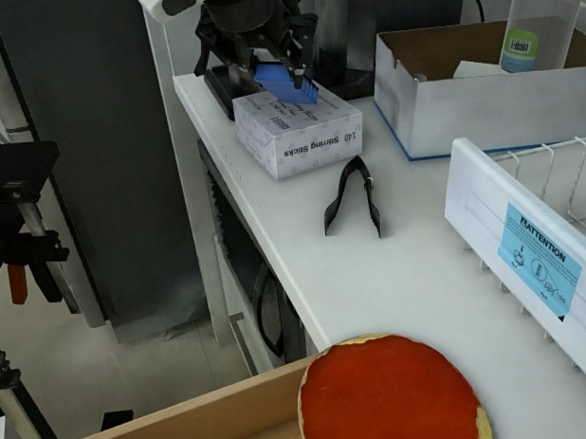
Is the spot at pixel (60, 255) in excess of 0.4m from the lens? Return a boolean.
True
At what distance from the camera does the white printed packet near (283, 136) appear?
Approx. 0.687m
Is it the case that the foam block near (276, 71) lies farther from the camera than the spot at pixel (425, 312)? Return a boolean.
True
